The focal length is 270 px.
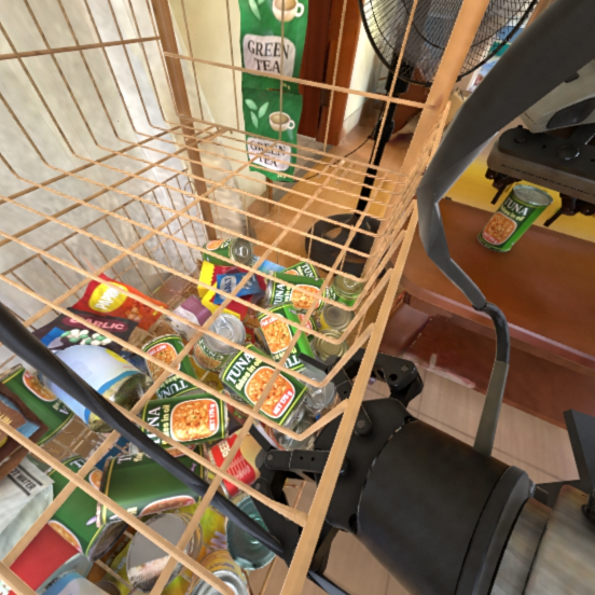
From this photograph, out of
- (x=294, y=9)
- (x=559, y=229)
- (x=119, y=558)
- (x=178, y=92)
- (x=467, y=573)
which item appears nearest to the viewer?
(x=467, y=573)

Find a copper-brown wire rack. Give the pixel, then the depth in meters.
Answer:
[437,115], 0.277 meters

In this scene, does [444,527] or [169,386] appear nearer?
[444,527]

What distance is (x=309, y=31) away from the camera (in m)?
1.466

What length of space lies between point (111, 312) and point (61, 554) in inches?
9.78

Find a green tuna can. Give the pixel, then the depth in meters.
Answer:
[499,232], 0.430 meters

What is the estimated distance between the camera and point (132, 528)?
448mm

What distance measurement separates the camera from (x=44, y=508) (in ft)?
0.777

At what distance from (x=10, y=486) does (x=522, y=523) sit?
1.201 feet

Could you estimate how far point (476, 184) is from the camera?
507 millimetres

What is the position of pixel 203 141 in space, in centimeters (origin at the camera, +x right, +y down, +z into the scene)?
(-12.3, -20.2, 34.6)

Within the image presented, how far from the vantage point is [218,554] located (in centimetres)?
27.2

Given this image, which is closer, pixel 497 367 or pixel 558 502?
pixel 558 502

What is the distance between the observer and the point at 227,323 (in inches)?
13.22

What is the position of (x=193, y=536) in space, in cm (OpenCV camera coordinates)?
(-10.5, 24.1, 26.2)

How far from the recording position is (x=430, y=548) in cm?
10.6

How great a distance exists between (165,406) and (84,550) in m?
0.131

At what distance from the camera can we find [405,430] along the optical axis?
0.471 ft

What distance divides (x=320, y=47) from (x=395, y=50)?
124.3cm
